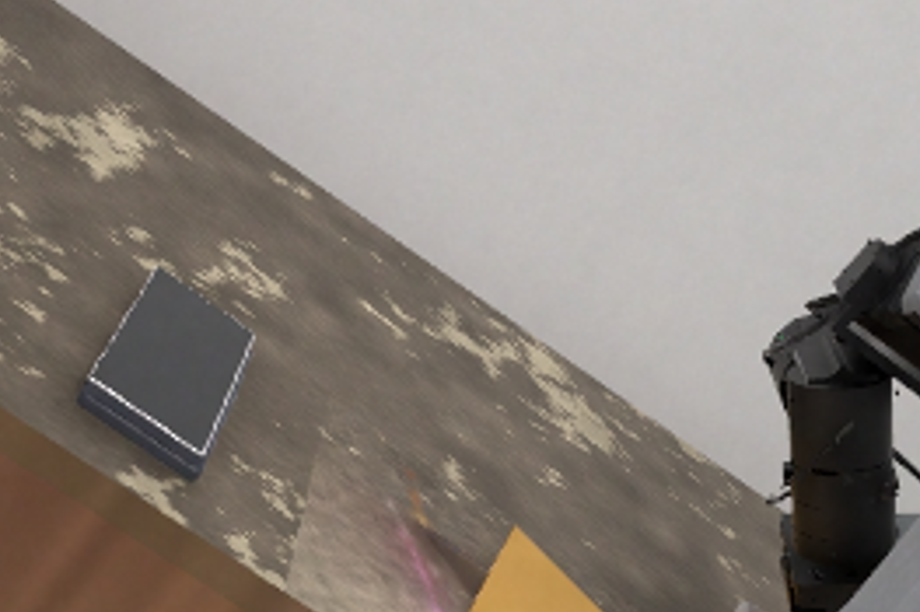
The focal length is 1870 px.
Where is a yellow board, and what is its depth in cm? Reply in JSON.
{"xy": [512, 603], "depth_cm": 109.6}
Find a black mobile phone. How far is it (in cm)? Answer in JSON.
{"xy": [159, 386], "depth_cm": 100.8}
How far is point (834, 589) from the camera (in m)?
1.016
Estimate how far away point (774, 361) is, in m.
1.114
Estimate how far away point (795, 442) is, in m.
1.040
